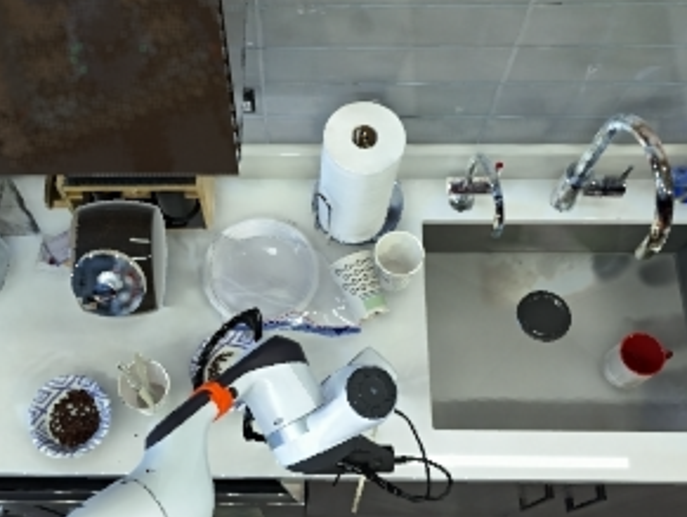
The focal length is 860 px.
Distance from camera: which is greater, point (459, 225) or the container at pixel (121, 225)? Use a full sentence. Answer: Of point (459, 225) and the container at pixel (121, 225), the more remote from the camera is point (459, 225).
What's the straight distance from the bowl at pixel (62, 383) over to point (593, 29)? Use a full sentence. Answer: The distance separating the bowl at pixel (62, 383) and point (593, 29) is roughly 1.08 m.
camera to the bowl at pixel (62, 383) distance pls
Use a full sentence. Answer: From the viewpoint of this photo, the bowl at pixel (62, 383) is 1.54 m away.
Point (133, 496) — depth? Use a full sentence. Answer: Point (133, 496) has a depth from the camera of 0.90 m.
Estimate how far from the lens point (520, 216) is. Use a full sentence. Answer: Point (520, 216) appears at a camera distance of 1.74 m.
please estimate depth for point (525, 357)
Use a full sentence. Answer: Measured from the camera, point (525, 357) is 1.81 m away.
Range to point (126, 289)? Use a full sentence. Answer: In camera coordinates, point (126, 289) has a depth of 1.48 m.
